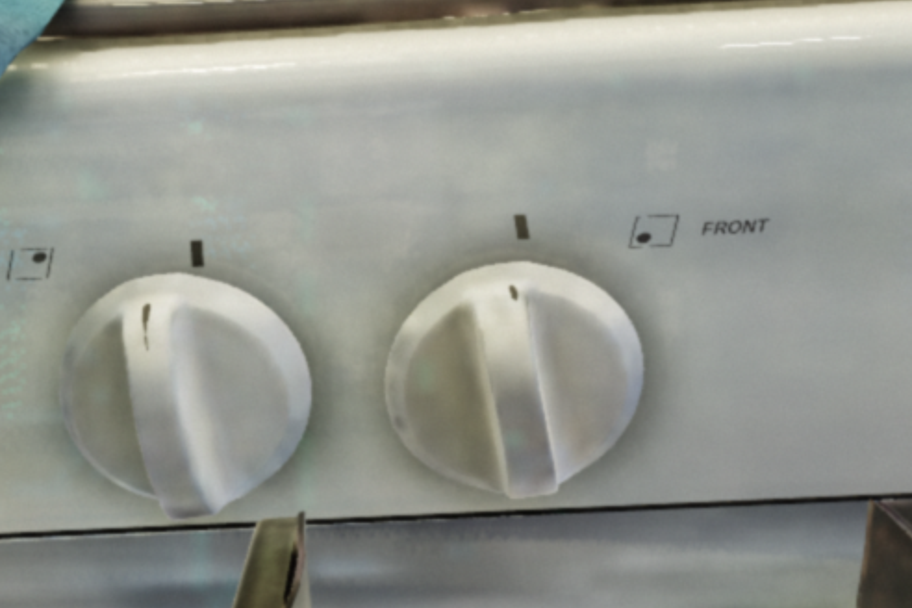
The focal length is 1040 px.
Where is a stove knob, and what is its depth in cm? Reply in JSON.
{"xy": [497, 342], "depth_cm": 21.5}
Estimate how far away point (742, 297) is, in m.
0.241
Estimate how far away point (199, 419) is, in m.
0.226
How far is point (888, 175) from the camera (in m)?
0.233
